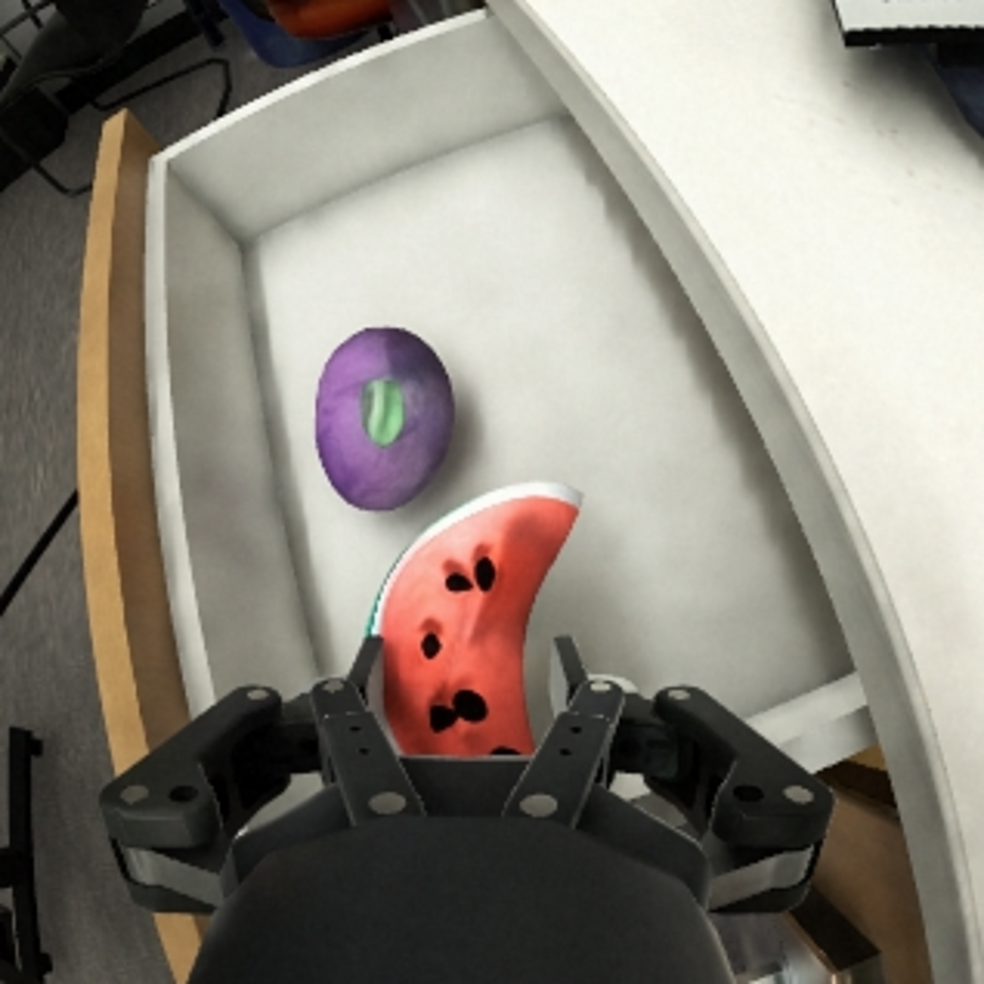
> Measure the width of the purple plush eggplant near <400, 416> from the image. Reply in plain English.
Maybe 6.0 cm.
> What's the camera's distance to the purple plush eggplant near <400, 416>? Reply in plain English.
The purple plush eggplant near <400, 416> sits about 25.8 cm away.
